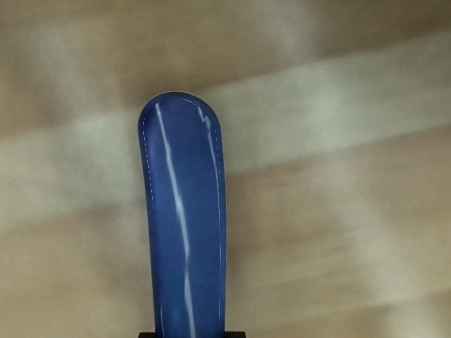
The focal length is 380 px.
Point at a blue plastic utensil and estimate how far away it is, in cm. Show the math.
Pixel: (175, 132)
Endpoints: (150, 266), (226, 259)
Span in pixels = √((226 − 150)² + (266 − 259)²) = 76 px
Real span ≈ 1.7 cm
Depth = focal length × real span / span in pixels = 380 × 1.7 / 76 = 8.5 cm
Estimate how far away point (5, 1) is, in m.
0.11
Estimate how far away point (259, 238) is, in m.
0.12
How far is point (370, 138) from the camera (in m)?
0.11
